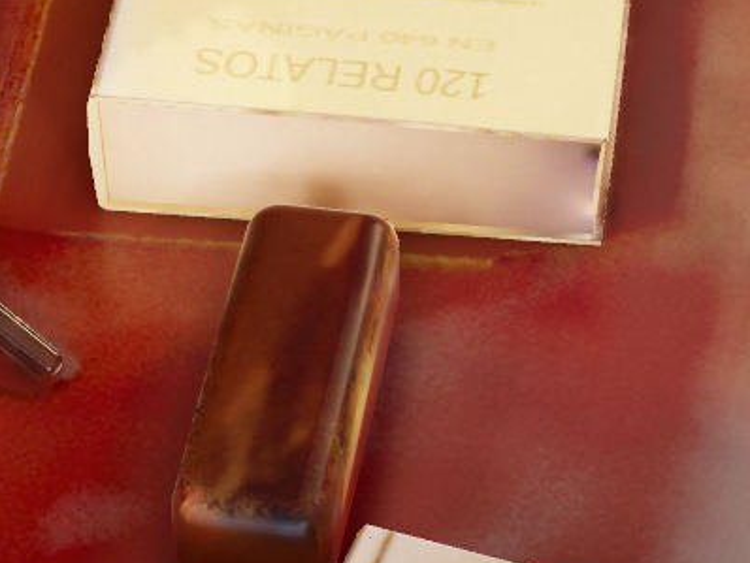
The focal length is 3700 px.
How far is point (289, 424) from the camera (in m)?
1.03
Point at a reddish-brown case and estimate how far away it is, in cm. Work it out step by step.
Location: (311, 313)
Edges: (203, 378), (371, 420)
Size in pixels = √((371 − 203)² + (420 − 378)²) = 173 px
Actual size ≈ 5.0 cm
Distance = focal length × actual size / size in pixels = 3700 × 5.0 / 173 = 106.9 cm
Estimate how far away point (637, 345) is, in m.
1.09
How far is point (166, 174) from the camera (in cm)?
113.3
